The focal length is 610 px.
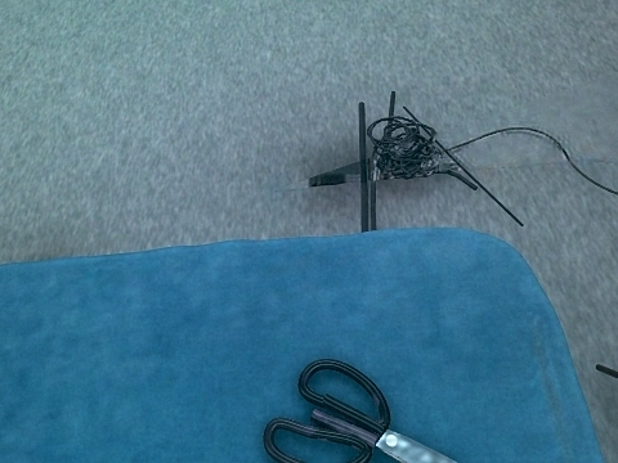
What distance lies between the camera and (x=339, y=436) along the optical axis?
1.170ft

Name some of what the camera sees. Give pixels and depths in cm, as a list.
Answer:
- scissors (392,448): 35.3 cm

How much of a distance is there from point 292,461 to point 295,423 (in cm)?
2.1

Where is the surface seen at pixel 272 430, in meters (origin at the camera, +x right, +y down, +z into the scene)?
(-0.022, 0.118, 0.361)

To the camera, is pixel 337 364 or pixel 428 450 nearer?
pixel 428 450

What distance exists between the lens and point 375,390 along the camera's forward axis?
1.215ft

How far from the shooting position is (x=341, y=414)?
1.197 feet

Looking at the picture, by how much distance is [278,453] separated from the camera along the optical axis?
353 mm

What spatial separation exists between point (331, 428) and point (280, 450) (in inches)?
1.28

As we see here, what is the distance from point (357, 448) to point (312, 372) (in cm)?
5.2

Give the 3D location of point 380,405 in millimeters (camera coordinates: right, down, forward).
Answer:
(42, 104, 365)

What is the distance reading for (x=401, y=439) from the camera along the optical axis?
0.356 m

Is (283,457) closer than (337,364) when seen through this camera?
Yes

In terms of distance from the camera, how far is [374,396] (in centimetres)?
36.9

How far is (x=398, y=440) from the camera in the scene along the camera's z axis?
0.355 metres

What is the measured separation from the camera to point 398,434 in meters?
0.358
